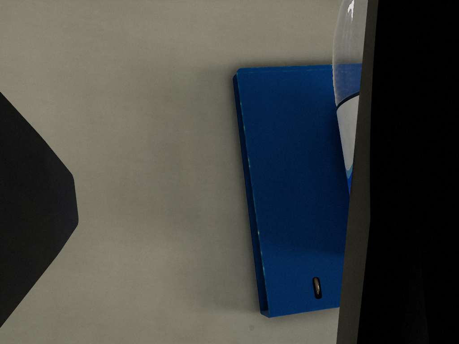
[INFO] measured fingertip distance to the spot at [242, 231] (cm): 19.8
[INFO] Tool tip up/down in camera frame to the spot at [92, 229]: down
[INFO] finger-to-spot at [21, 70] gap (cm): 23.5
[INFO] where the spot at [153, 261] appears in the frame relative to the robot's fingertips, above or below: below
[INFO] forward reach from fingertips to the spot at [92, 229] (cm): 15.8
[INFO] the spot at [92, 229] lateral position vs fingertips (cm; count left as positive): +8.4
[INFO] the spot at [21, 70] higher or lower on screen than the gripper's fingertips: higher
